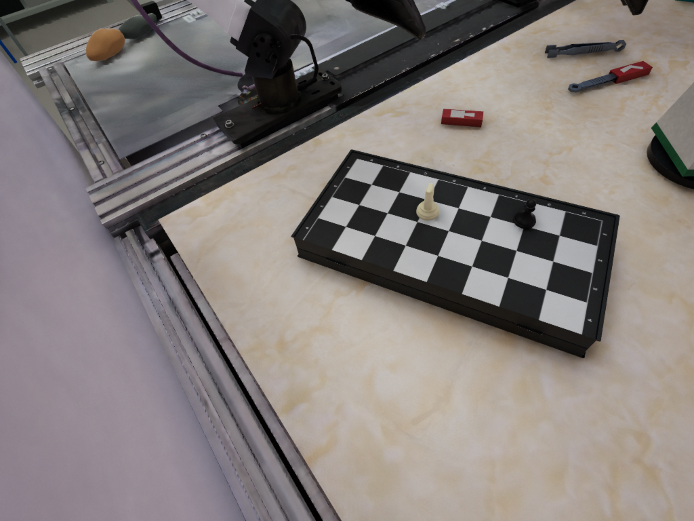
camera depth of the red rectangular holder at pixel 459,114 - 23.6 inches
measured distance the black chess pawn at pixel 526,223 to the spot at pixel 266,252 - 11.7 inches
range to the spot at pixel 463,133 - 23.4 inches
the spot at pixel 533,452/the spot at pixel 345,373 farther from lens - The spot at pixel 345,373
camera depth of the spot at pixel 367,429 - 14.6 inches
